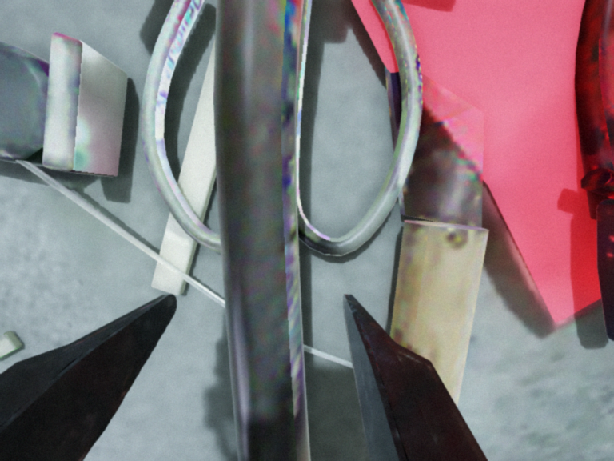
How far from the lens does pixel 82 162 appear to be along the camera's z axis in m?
0.09

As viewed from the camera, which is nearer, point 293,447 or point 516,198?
point 293,447

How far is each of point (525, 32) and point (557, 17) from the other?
1.3cm

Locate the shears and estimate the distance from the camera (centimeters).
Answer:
(413, 96), 9.2 centimeters

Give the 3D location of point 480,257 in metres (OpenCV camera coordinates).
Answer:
(0.066, 0.010, 0.087)

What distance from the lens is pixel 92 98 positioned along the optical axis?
0.09 m

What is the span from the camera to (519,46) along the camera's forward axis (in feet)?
0.32

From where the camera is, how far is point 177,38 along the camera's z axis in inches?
3.68

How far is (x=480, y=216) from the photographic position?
10.7 centimetres

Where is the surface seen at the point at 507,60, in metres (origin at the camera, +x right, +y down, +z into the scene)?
(0.085, -0.072, 0.098)

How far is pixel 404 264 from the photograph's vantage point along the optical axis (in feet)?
0.32

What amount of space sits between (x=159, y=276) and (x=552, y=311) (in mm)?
202

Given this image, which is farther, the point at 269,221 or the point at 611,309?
the point at 611,309

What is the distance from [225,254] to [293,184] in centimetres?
3.3

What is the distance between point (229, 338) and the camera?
0.278ft

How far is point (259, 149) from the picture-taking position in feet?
0.22

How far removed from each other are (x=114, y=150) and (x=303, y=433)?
148mm
